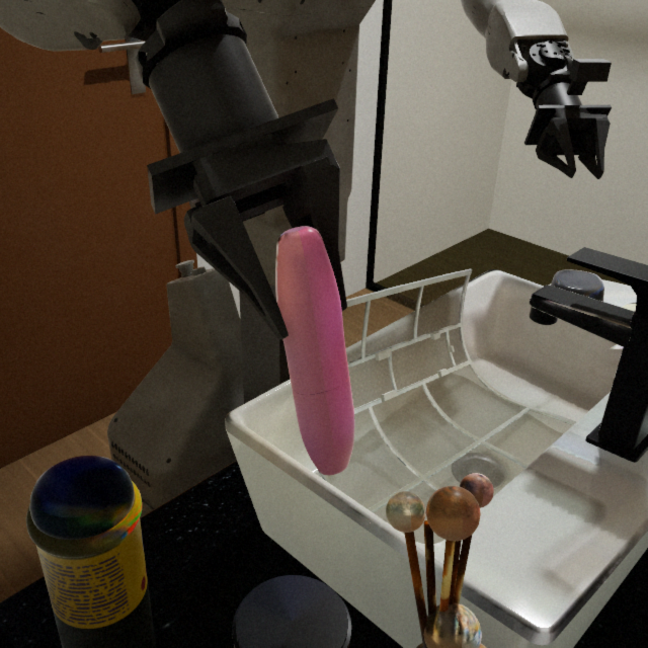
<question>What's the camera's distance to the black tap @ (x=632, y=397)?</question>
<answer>21.3 inches</answer>
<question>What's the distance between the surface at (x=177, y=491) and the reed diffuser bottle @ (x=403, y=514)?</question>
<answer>45.3 inches</answer>
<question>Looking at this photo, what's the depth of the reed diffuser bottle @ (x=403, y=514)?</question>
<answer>12.4 inches</answer>
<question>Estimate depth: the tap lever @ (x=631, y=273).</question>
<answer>20.2 inches</answer>
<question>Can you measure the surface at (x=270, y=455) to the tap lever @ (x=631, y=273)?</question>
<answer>12.2 inches</answer>
